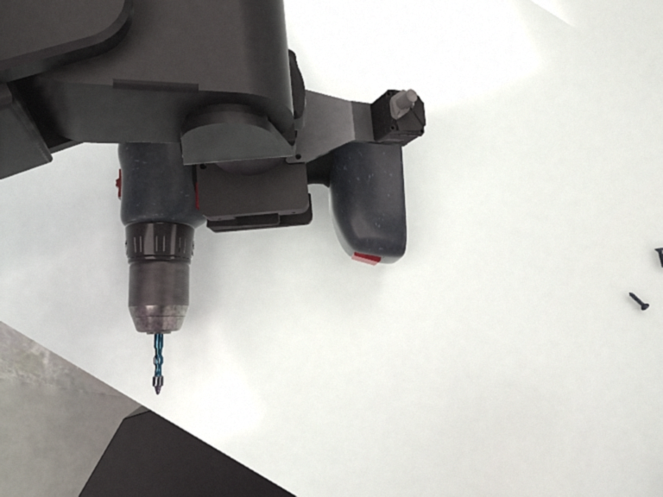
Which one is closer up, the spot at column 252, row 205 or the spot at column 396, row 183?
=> the spot at column 252, row 205
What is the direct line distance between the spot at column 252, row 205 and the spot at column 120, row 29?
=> about 13.5 centimeters
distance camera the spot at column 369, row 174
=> about 34.8 centimeters
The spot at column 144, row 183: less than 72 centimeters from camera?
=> yep
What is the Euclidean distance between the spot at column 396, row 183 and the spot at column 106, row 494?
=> about 79.1 centimeters
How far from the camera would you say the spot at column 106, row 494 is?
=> about 82.9 centimeters
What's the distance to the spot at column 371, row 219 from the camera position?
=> about 34.3 centimeters
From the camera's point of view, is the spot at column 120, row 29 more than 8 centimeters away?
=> yep
